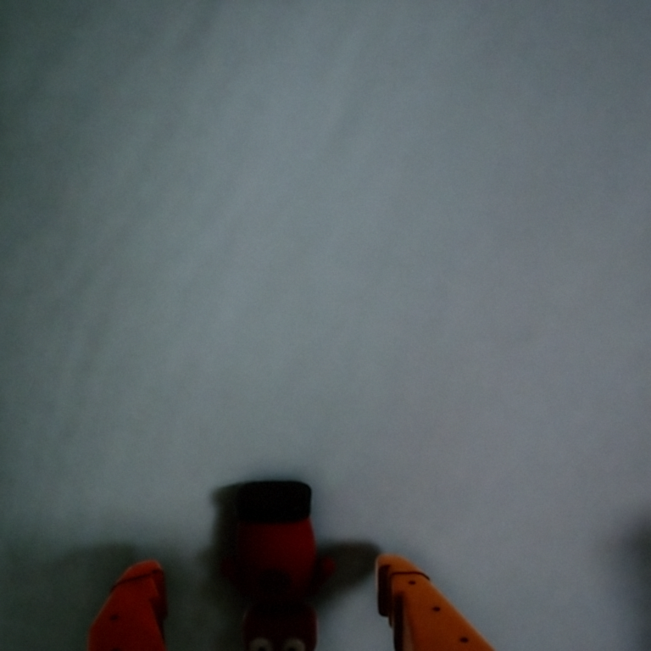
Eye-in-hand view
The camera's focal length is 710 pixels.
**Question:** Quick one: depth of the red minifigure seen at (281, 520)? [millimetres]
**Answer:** 150

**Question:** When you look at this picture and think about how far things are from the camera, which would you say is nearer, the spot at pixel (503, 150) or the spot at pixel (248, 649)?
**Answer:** spot at pixel (503, 150)

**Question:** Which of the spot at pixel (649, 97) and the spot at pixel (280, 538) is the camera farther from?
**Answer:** spot at pixel (280, 538)

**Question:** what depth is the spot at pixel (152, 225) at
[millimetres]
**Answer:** 141

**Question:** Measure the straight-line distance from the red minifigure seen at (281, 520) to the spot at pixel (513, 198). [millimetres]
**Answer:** 81

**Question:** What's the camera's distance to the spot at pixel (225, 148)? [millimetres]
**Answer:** 135

